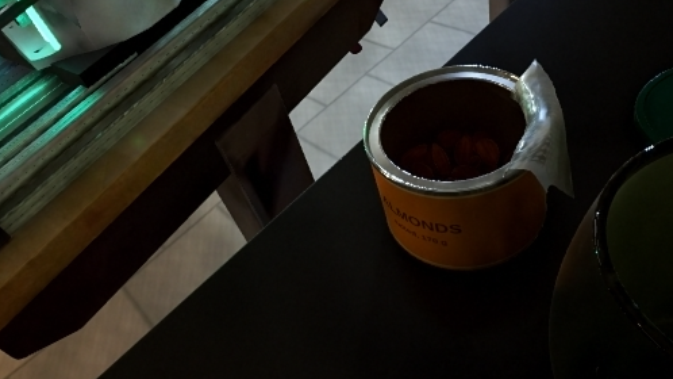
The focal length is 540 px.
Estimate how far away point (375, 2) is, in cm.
64.3
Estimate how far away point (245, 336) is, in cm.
27.6
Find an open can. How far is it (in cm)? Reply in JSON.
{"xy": [484, 100], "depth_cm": 28.7}
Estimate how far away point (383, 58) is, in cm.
167.2
